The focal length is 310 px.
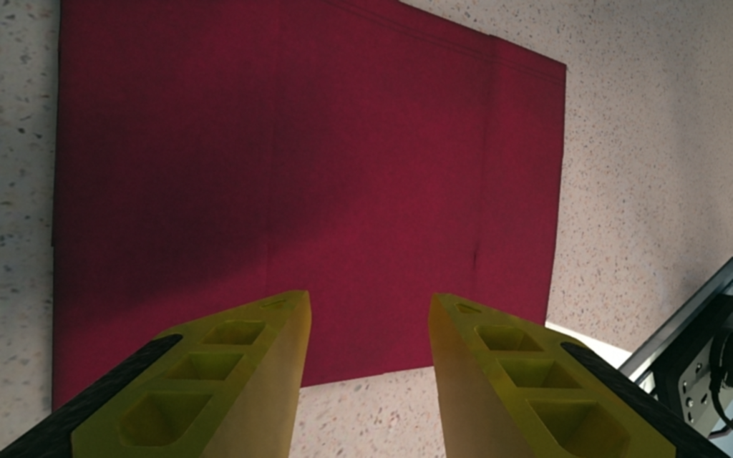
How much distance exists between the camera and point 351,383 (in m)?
0.19

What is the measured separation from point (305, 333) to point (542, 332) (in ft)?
0.20

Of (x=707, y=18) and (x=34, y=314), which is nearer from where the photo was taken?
(x=34, y=314)

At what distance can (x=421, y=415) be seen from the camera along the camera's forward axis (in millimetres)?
216

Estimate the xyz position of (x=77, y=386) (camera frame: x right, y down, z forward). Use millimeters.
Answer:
(-119, 64, 129)

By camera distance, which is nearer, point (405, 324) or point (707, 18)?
point (405, 324)

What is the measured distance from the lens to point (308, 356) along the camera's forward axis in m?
0.17

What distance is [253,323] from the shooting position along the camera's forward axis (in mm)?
73

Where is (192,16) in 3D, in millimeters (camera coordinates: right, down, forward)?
(-76, -93, 139)

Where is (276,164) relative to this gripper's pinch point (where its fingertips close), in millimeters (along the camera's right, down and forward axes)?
(-46, -56, 61)

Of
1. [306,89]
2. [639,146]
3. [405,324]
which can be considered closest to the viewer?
[306,89]

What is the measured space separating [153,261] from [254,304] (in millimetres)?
84

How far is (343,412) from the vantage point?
0.627 feet

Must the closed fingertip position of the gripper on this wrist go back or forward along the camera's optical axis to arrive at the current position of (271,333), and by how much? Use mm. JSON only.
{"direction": "back", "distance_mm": 29}

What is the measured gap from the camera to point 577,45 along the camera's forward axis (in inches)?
10.75

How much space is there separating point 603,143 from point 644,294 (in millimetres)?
172

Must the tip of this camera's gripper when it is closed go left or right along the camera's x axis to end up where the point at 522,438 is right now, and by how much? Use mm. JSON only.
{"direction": "right", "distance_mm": 20}

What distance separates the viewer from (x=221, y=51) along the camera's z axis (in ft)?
0.47

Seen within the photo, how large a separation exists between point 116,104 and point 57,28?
1.64 inches

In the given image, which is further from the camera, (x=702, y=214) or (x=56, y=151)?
(x=702, y=214)

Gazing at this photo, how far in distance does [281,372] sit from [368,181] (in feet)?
0.42

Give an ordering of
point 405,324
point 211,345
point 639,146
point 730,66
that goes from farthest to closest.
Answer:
point 730,66 > point 639,146 > point 405,324 > point 211,345

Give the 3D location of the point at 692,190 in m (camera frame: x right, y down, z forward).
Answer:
(0.386, -0.045, 0.372)

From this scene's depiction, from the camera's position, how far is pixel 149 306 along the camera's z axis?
13.7 centimetres

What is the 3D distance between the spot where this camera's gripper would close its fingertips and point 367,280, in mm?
87

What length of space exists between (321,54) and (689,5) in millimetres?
459

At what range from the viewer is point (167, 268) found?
0.455 ft
